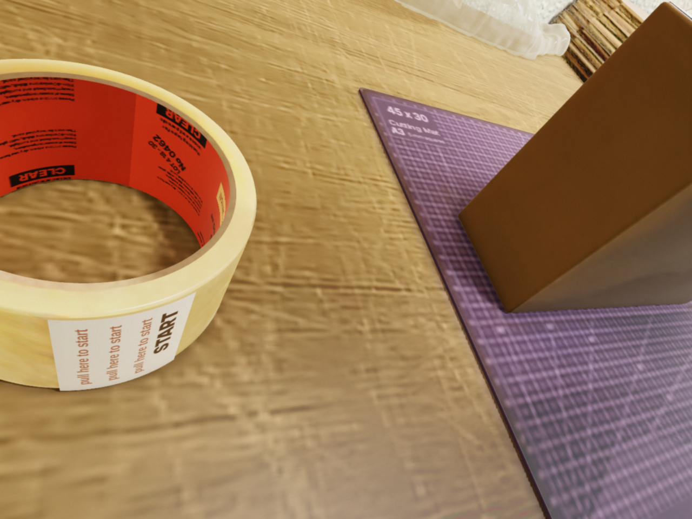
Question: Of the tape roll at pixel (108, 330) and the spot at (647, 461), which has the smaller depth?
Answer: The tape roll at pixel (108, 330).

Question: In this photo, does the spot at (90, 171) lie less than 30 centimetres from the point the shot was taken from? (yes/no)
Answer: Yes.

Question: camera to the spot at (653, 450) distance pls
Answer: ~21.6 centimetres.

Question: Who is nearer to the camera, the spot at (4, 348) or the spot at (443, 114)?
Answer: The spot at (4, 348).

Question: the depth at the spot at (659, 433)?
Answer: ~22.6 centimetres.

Question: What depth does the camera see the spot at (12, 64) at?
Answer: ~12.6 centimetres.

Question: From the spot at (12, 64), how far is the tape roll at pixel (108, 330)?
Answer: ~9.0 centimetres.

